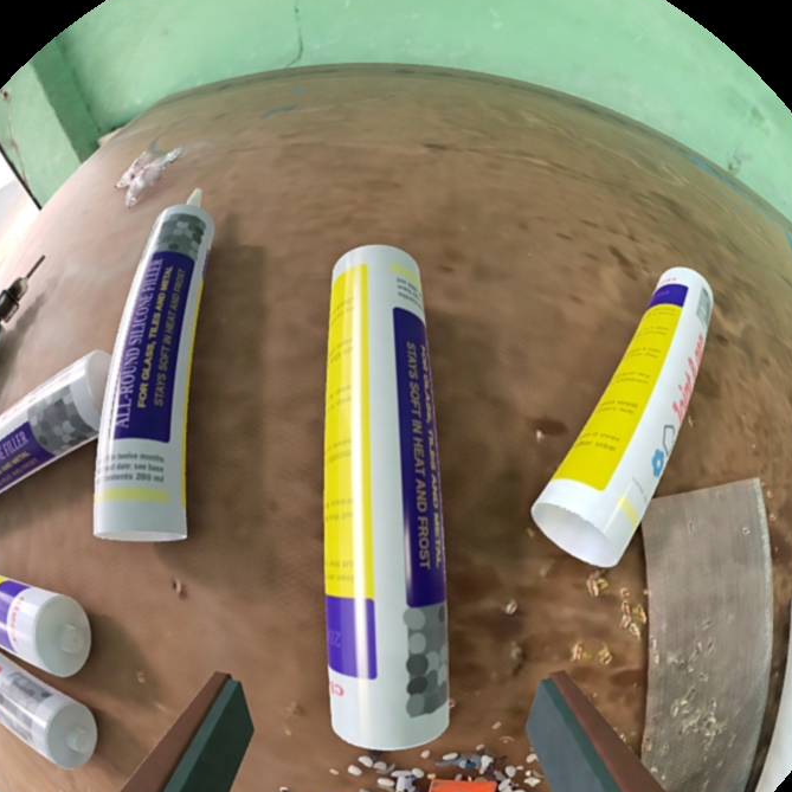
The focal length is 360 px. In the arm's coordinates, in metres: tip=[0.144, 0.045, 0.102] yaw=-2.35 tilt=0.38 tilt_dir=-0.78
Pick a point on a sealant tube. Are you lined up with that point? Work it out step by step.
Sealant tube: at (149, 393)
Spot straight below the gripper: (389, 664)
Error right in the image ≈ -0.111 m
Error up in the image ≈ 0.103 m
Image right, in the arm's axes = (cos(yaw), sin(yaw)) = (cos(-2.35), sin(-2.35)) = (-0.703, -0.711)
Image up, in the arm's axes = (-sin(yaw), cos(yaw)) = (0.711, -0.703)
Move = error right × image right + error up × image up = -0.111 × (-0.703, -0.711) + 0.103 × (0.711, -0.703) = (0.151, 0.007) m
Goal = tip + move = (0.144, 0.045) + (0.151, 0.007) = (0.295, 0.052) m
Length of the move = √(0.151² + 0.007²) = 0.151 m
Lined up (within 0.02 m)? 0.151 ≥ 0.02, so no
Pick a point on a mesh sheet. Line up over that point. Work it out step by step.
Mesh sheet: at (686, 687)
Spot straight below the gripper: (389, 664)
Error right in the image ≈ 0.180 m
Error up in the image ≈ -0.063 m
Image right, in the arm's axes = (cos(yaw), sin(yaw)) = (cos(-2.35), sin(-2.35)) = (-0.703, -0.711)
Image up, in the arm's axes = (-sin(yaw), cos(yaw)) = (0.711, -0.703)
Move = error right × image right + error up × image up = 0.180 × (-0.703, -0.711) + (-0.063) × (0.711, -0.703) = (-0.171, -0.084) m
Goal = tip + move = (0.144, 0.045) + (-0.171, -0.084) = (-0.027, -0.039) m
Length of the move = √((-0.171)² + (-0.084)²) = 0.191 m
Lined up before the move (within 0.02 m)? 0.191 ≥ 0.02, so no
